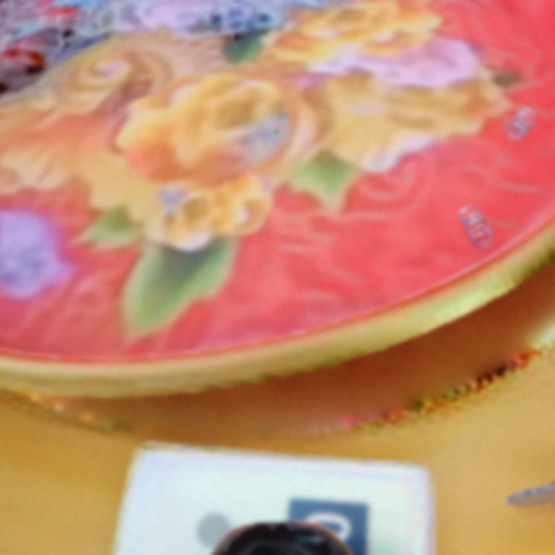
Ranking point column 68, row 48 and the red round tray seen at column 275, row 155 by depth, the farther comes out as point column 68, row 48.
Ranking point column 444, row 113 and point column 53, row 317 by depth, the farther comes out as point column 444, row 113.
Ranking point column 292, row 327 and point column 138, row 175 by depth, the farther comes out as point column 138, row 175.
The Euclidean distance from the red round tray seen at column 275, row 155 to point column 138, row 175 measures 0.031 metres.
Point column 404, row 145 has a depth from the camera of 0.139 metres.
The distance from the camera to point column 374, row 215 is 0.127 metres.
Measured in 3D, the distance from point column 404, row 145 to point column 374, row 215 is 0.023 metres.
